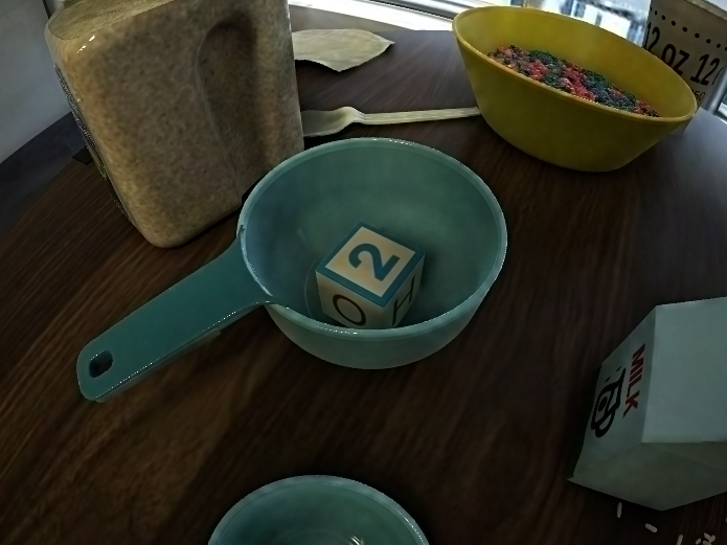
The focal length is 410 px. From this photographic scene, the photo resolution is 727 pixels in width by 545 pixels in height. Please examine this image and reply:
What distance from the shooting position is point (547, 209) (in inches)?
8.60

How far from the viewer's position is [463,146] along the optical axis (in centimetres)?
25.3

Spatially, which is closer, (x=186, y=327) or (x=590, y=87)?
(x=186, y=327)

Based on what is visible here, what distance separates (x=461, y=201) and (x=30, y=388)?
8.68 inches

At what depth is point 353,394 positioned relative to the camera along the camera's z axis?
157 millimetres

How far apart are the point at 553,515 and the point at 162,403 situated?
16.1cm

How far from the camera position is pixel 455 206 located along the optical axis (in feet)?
0.54

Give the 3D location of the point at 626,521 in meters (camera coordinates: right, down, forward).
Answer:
(0.102, 0.097, 0.118)

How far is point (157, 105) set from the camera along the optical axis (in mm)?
145

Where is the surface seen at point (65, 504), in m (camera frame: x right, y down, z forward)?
(-0.125, 0.096, 0.122)

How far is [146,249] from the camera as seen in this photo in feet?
0.67

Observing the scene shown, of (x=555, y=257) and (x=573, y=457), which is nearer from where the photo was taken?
(x=573, y=457)

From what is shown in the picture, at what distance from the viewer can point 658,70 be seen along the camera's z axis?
235 mm

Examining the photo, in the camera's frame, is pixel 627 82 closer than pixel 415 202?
No

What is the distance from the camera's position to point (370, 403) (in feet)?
0.51

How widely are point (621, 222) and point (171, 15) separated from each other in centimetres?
25.3

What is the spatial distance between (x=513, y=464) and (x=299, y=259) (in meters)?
0.12
